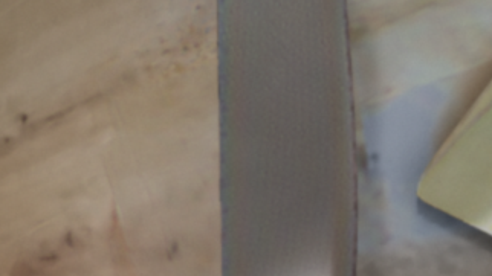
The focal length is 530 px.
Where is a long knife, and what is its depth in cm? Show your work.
Location: (277, 151)
Edge pixels: (218, 159), (357, 157)
Span in the image = sqrt((357 - 218)^2 + (159 - 157)^2) = 139 px
Real span ≈ 2.9 cm
Depth = focal length * real span / span in the image = 530 * 2.9 / 139 = 11.1 cm
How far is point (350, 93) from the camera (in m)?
0.109
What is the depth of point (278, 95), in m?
0.109
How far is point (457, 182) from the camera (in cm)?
25.0
